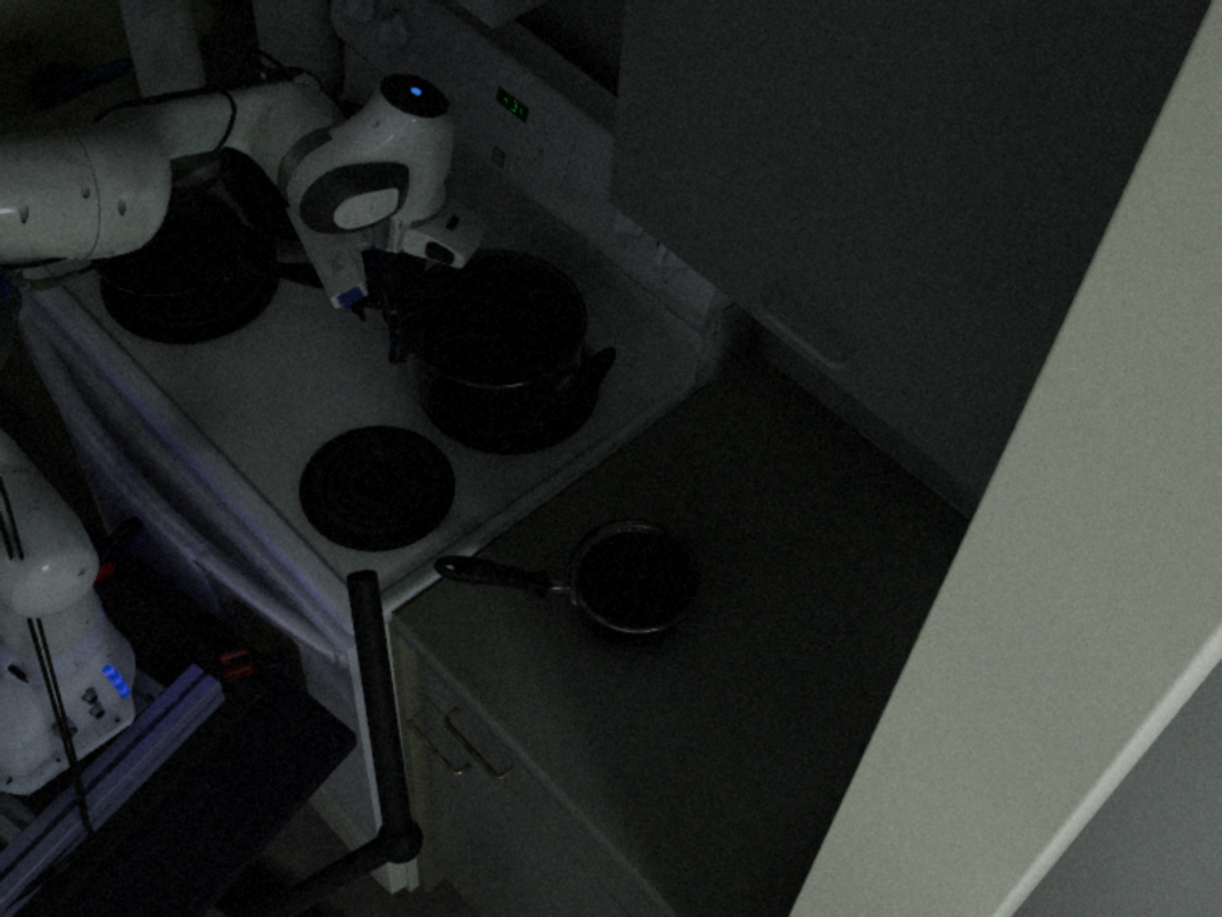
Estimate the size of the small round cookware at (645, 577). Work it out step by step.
Actual span ≈ 14.9 cm
Edges: (571, 577), (701, 577)
Span in pixels = 701 - 571 = 130 px
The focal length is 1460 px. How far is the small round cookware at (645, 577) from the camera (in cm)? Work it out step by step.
Distance = focal length * actual span / span in pixels = 1460 * 14.9 / 130 = 167.3 cm
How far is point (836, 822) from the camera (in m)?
1.003
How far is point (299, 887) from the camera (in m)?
1.502
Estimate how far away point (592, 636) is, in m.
1.698
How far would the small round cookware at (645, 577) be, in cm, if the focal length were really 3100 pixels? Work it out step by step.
Distance = focal length * actual span / span in pixels = 3100 * 14.9 / 130 = 355.3 cm
